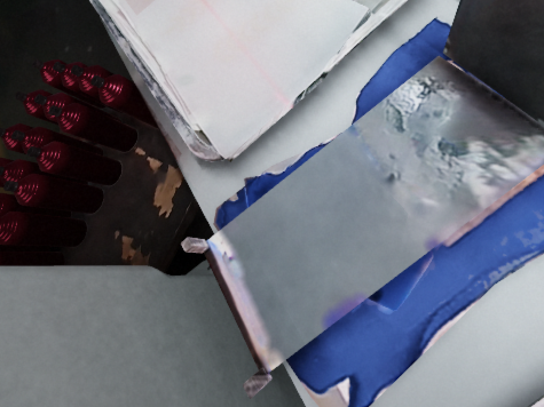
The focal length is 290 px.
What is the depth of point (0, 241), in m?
0.677
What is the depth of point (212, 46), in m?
0.263
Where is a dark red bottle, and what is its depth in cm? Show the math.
Pixel: (40, 228)
Opposite edges: (33, 245), (34, 213)
Apparent size = √((34 - 33)² + (245 - 213)²) = 32 px
True size ≈ 7.9 cm
Distance = focal length × true size / apparent size = 290 × 7.9 / 32 = 71.6 cm
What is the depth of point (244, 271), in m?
0.192
